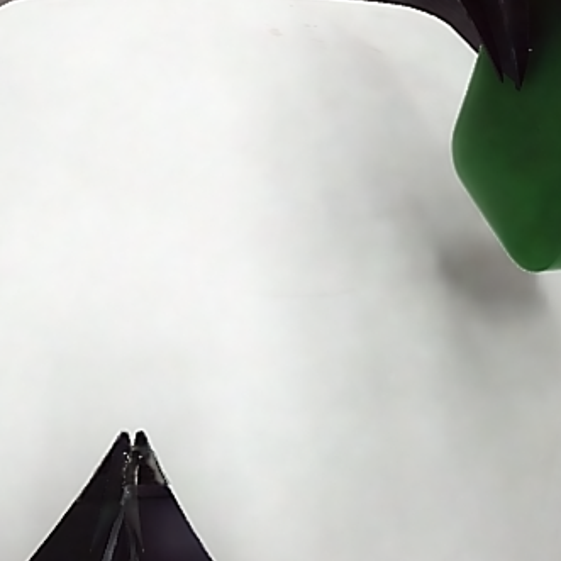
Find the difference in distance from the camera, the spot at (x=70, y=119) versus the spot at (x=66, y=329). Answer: 89 mm.
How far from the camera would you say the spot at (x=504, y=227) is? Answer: 193 mm.
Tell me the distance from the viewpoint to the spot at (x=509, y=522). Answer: 167 mm.
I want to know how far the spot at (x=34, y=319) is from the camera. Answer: 190 mm.
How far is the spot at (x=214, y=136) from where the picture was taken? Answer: 285 mm.
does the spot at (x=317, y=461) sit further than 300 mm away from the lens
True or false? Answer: False.
